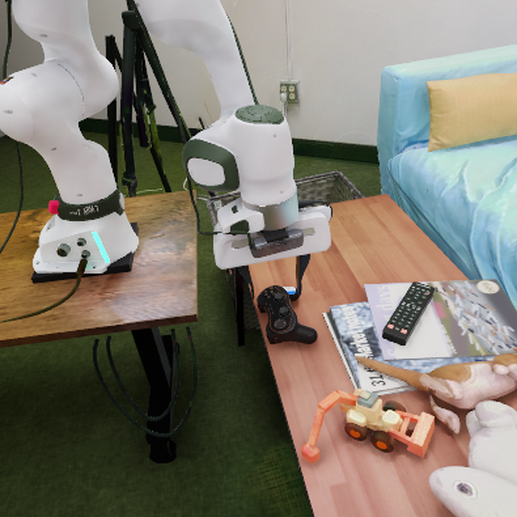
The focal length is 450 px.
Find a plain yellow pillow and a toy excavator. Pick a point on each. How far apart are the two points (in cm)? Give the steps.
Plain yellow pillow: at (467, 114), depth ≈ 144.9 cm
Toy excavator: at (392, 411), depth ≈ 65.6 cm
Gap in the image plane ≈ 85.3 cm
Depth gap = 144.9 - 65.6 = 79.3 cm
Straight-line distance = √(gap in the image plane² + depth gap²) = √(85.3² + 79.3²) = 116.5 cm
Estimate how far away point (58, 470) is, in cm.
118.5
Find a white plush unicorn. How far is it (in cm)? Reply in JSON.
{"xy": [505, 508], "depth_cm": 51.5}
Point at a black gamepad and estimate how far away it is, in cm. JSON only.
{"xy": [271, 296], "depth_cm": 89.5}
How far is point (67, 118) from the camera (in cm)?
75.8
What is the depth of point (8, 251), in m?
1.034
